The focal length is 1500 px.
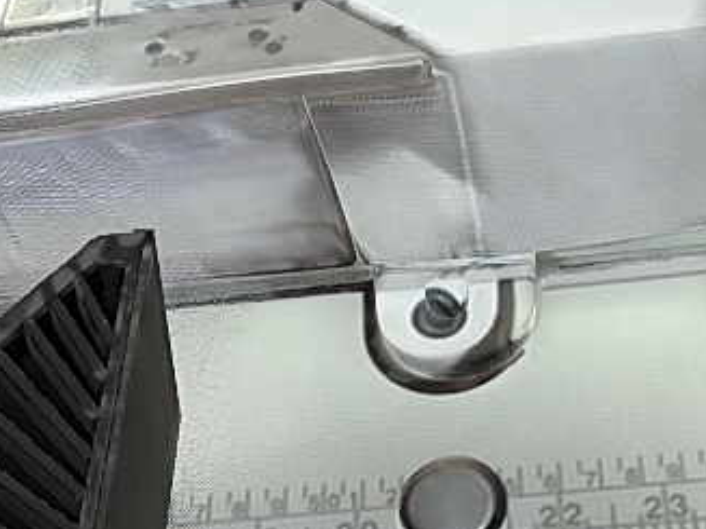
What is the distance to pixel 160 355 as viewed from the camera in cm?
13.4

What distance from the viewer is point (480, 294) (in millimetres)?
398

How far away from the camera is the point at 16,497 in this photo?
11.1 centimetres

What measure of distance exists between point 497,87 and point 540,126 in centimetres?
1.8

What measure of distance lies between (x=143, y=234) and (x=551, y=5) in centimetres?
22.0

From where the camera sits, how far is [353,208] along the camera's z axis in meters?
0.38

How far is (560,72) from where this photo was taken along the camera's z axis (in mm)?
334

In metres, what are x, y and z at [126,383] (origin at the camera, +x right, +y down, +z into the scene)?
(-0.018, 0.009, 0.118)

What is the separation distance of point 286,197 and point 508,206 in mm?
56

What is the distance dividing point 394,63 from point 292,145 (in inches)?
1.79

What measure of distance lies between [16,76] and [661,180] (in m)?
0.16

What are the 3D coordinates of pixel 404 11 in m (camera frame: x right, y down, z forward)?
(0.012, -0.057, 0.338)

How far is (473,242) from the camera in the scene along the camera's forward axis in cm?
39.1

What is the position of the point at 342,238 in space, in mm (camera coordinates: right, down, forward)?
(-3, -7, 397)

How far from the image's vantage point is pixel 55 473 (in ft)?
0.37

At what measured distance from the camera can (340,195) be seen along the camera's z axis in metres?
0.38

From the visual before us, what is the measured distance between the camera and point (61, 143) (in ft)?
1.20
